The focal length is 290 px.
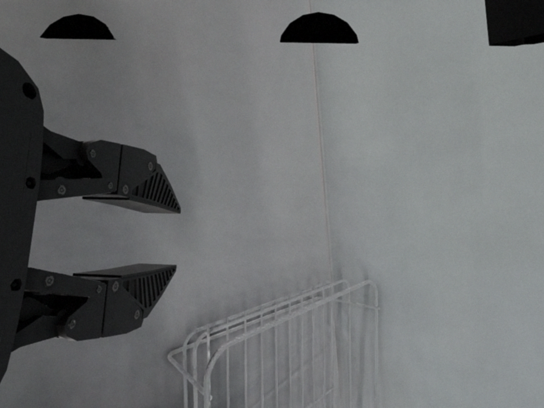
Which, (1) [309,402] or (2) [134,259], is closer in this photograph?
(2) [134,259]

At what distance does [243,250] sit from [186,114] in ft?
0.613

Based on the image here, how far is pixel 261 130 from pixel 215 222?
5.93 inches

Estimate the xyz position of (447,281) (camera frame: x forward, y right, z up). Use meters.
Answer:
(0.400, 0.242, -0.107)

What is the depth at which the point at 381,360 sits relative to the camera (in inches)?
19.30

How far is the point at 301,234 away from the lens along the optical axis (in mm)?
473

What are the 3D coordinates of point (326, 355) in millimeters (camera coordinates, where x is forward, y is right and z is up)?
(522, 98, -275)

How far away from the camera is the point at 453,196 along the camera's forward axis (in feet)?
1.252

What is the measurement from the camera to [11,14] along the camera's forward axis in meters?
0.225

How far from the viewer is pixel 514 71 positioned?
32.3 cm

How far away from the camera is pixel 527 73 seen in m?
0.316

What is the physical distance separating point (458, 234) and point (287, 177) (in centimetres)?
24.6

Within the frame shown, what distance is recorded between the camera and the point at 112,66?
0.905ft

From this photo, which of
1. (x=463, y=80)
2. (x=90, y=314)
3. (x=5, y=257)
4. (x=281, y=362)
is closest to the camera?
(x=5, y=257)

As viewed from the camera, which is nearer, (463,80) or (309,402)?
(463,80)

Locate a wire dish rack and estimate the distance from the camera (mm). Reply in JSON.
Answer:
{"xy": [332, 297], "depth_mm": 368}

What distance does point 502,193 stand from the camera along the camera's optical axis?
1.133 feet

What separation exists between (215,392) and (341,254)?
29.3 cm
